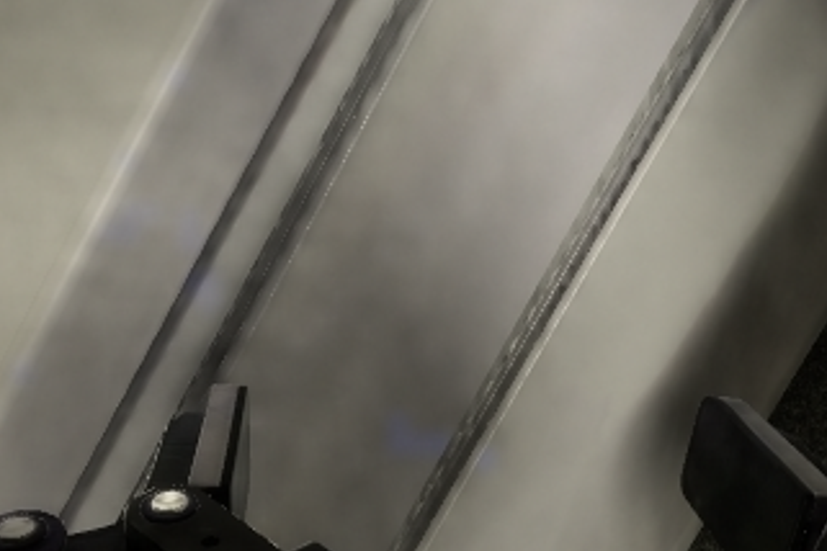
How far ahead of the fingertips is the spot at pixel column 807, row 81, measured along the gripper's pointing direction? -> Roughly 34.6 centimetres ahead of the tips.
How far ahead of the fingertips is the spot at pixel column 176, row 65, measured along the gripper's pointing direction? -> Roughly 5.3 centimetres ahead of the tips.
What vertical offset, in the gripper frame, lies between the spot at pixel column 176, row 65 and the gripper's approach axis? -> Moving 6.2 centimetres up aligns it.
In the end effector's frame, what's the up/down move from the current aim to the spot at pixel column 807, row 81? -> It's 3.1 centimetres up.
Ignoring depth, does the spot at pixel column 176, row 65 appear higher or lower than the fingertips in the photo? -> The spot at pixel column 176, row 65 is higher in the photo.
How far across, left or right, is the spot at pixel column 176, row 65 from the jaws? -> About 6.1 centimetres left.
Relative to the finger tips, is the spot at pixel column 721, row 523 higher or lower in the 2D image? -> In the 2D image, the spot at pixel column 721, row 523 appears lower than the finger tips.
